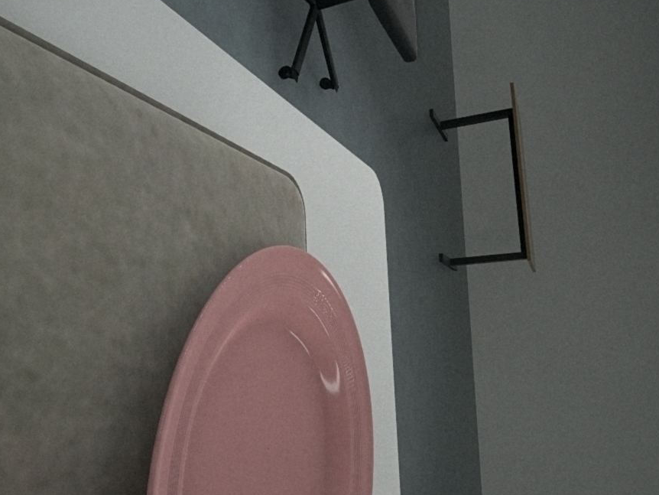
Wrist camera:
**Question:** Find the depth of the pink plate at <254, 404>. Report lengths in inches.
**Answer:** about 9.6 in

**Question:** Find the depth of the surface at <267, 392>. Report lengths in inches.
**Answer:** about 10.1 in

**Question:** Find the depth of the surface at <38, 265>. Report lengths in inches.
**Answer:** about 6.1 in

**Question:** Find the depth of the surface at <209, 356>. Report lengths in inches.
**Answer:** about 7.6 in

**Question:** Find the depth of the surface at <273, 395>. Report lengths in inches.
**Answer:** about 10.3 in

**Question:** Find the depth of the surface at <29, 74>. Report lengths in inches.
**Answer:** about 6.3 in

